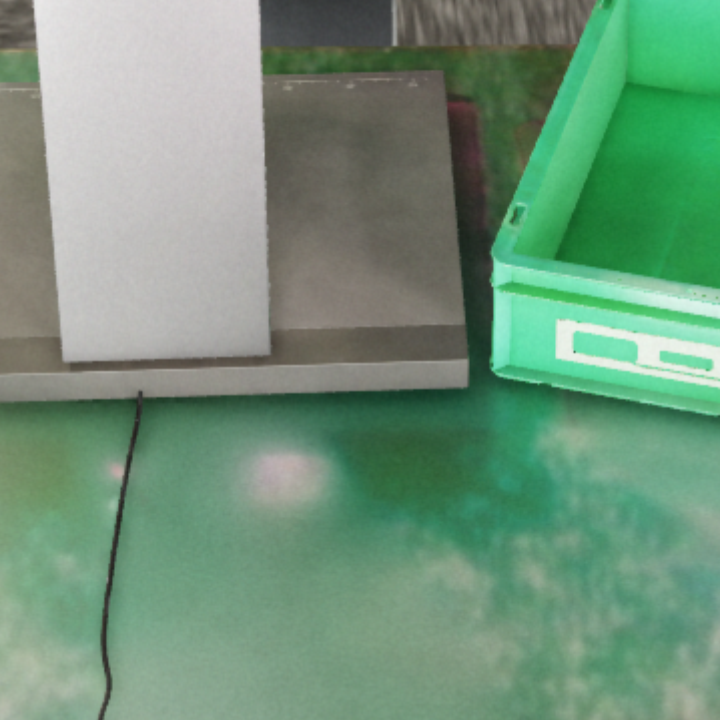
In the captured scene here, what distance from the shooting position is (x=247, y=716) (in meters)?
2.54

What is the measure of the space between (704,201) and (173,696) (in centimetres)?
65.8

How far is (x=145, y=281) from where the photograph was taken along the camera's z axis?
271.6cm

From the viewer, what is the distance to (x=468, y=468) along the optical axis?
2724 millimetres

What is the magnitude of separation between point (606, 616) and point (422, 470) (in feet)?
0.65

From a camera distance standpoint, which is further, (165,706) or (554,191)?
(554,191)

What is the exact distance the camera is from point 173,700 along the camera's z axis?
2550mm

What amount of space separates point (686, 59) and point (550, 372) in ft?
1.23

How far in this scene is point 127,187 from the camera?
2.66 m

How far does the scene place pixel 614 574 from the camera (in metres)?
2.64

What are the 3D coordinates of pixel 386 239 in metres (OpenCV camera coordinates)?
(0.020, -0.091, 2.869)

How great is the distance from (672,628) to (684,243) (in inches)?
16.38

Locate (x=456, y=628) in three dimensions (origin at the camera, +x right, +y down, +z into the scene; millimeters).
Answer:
(66, 184, 2599)

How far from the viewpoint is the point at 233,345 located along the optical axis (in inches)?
108.60

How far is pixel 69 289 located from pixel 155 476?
0.15 m

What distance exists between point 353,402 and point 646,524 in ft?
0.81

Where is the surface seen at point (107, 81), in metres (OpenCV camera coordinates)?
(-0.173, -0.191, 2.601)

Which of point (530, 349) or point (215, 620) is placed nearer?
point (215, 620)

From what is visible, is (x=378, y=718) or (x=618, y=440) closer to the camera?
(x=378, y=718)

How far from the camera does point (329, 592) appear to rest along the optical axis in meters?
2.63

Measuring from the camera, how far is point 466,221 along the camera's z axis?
2.94m
